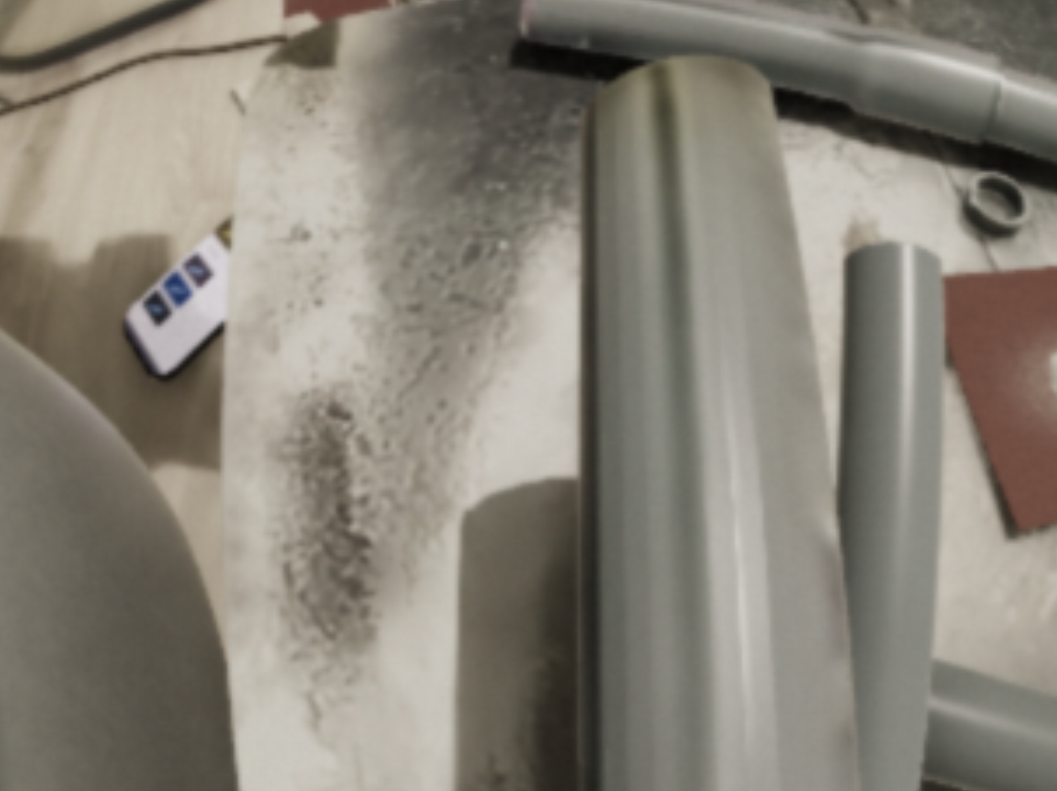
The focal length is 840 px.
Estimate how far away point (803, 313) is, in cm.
9.4
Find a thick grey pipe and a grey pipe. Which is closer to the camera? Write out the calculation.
Thick grey pipe: pixel (719, 470), depth ≈ 8.0 cm
Grey pipe: pixel (971, 736), depth ≈ 15.4 cm
Depths: 8.0 < 15.4
Closer to the camera: thick grey pipe
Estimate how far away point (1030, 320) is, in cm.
22.7
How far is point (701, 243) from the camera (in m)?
0.091
